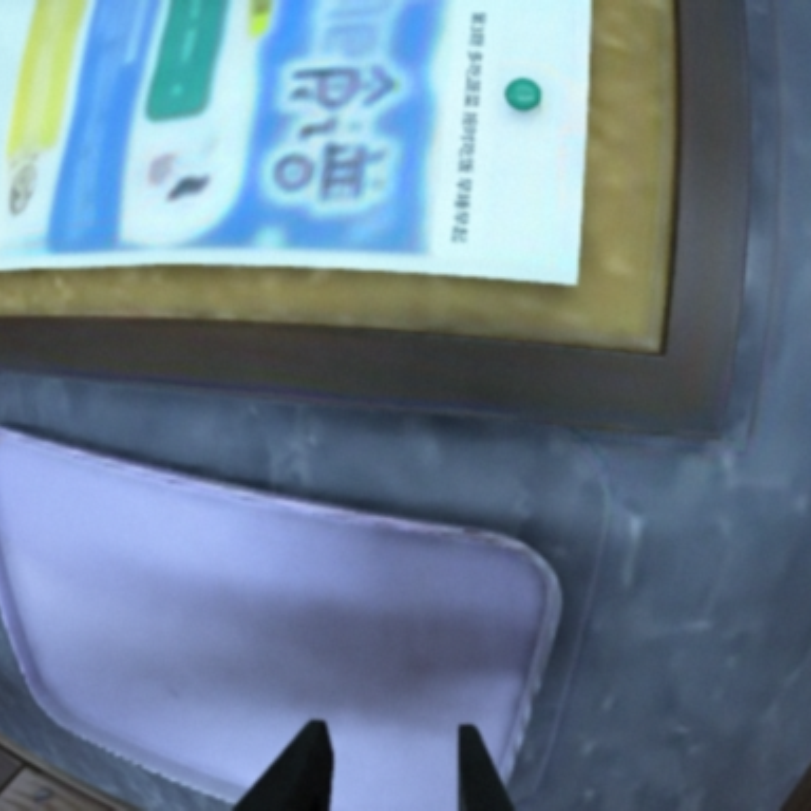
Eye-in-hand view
The point at (533, 748) sideways from the fingers: how far (cm)? A rough figure will do. -> Right by 5 centimeters
The point at (51, 60) sideways from the fingers: how far (cm)? A rough figure will do. -> Left by 16 centimeters
The point at (129, 70) sideways from the fingers: how far (cm)? A rough figure will do. -> Left by 11 centimeters
What advance is still needed to bring the fingertips level with the point at (51, 60) (cm)? A rough figure will do. -> Around 13 centimeters
